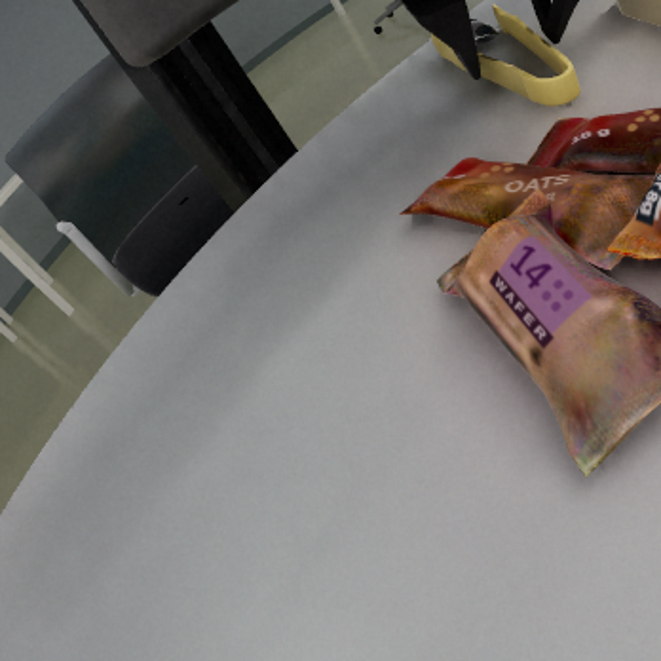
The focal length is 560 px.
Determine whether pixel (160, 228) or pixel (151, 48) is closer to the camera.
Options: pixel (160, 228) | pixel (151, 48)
pixel (151, 48)
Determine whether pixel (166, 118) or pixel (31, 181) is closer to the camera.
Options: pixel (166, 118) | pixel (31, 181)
pixel (166, 118)
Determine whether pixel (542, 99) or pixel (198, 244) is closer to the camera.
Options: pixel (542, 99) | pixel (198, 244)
pixel (542, 99)
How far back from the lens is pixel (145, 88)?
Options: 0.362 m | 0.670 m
0.670 m
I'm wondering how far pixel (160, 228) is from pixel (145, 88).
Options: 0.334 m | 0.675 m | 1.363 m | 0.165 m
0.675 m
